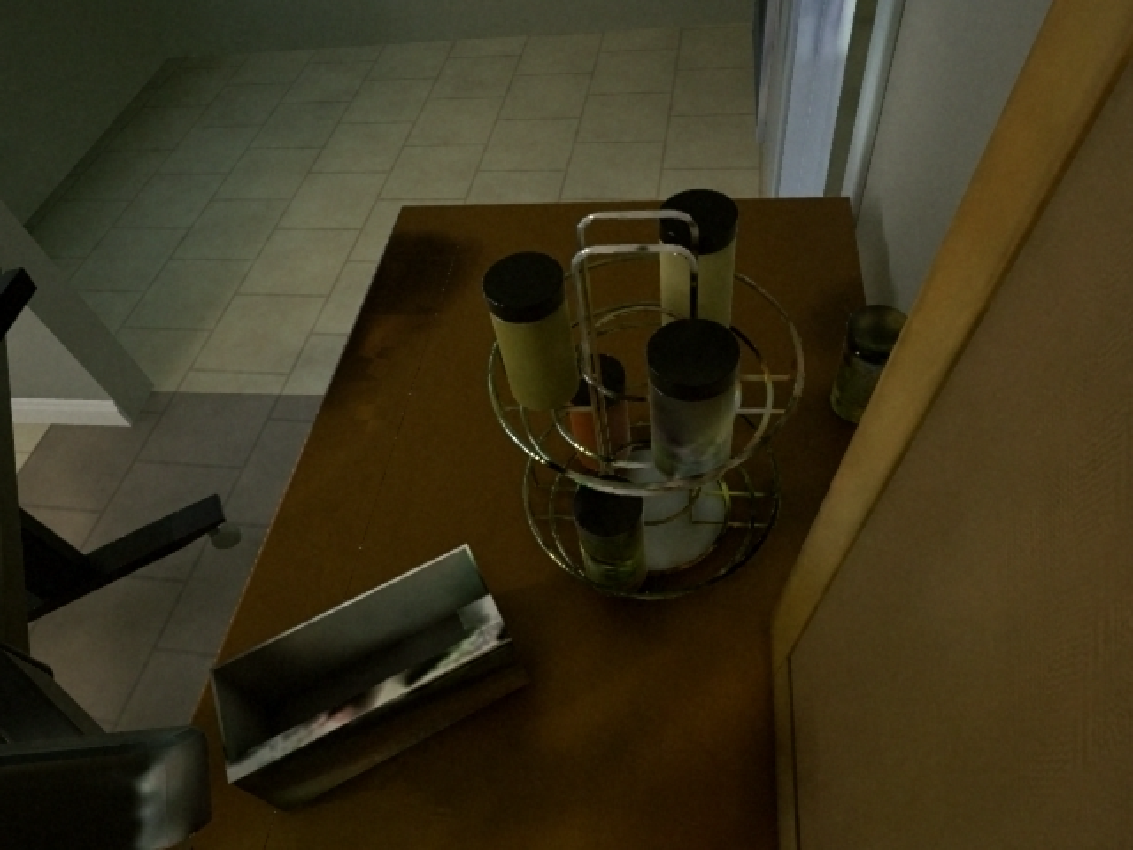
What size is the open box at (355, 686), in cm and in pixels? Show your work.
Actual size ≈ 17.1 cm
Edges: (223, 752), (500, 614)
Size in the image = √((500 − 223)² + (752 − 614)²) = 309 px
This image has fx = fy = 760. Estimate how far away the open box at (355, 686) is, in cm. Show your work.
Depth = focal length × actual size / size in the image = 760 × 17.1 / 309 = 42.1 cm
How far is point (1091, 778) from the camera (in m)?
0.158
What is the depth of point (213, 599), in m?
1.575
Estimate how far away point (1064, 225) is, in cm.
18.6
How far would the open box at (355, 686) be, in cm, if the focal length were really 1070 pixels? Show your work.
Depth = focal length × actual size / size in the image = 1070 × 17.1 / 309 = 59.2 cm
